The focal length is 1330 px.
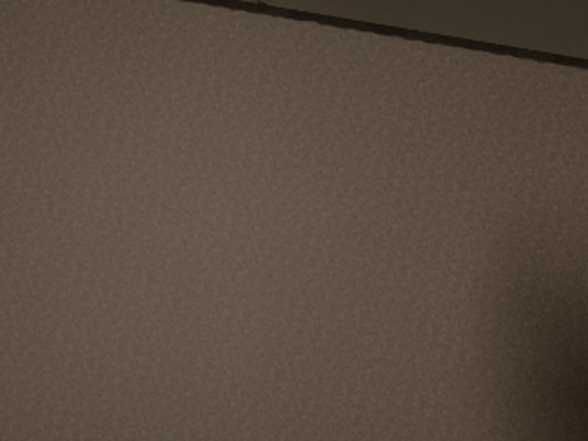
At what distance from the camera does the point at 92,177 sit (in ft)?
3.99

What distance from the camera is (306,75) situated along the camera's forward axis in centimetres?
119.2

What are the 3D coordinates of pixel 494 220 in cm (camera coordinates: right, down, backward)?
(17.6, 0.0, -115.7)

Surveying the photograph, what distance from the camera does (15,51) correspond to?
123.5 centimetres

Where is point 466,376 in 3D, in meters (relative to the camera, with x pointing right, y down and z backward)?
(0.150, 0.136, -1.153)

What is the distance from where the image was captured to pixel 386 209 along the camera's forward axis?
1173mm

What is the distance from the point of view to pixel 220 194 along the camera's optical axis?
119.7 cm

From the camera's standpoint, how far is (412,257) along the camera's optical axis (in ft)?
3.83

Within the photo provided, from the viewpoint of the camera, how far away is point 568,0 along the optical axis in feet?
2.87

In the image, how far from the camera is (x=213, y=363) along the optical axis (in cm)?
118.9

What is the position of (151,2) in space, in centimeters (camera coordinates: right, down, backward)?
(-12.7, -19.7, -121.8)

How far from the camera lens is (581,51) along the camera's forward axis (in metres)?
1.03
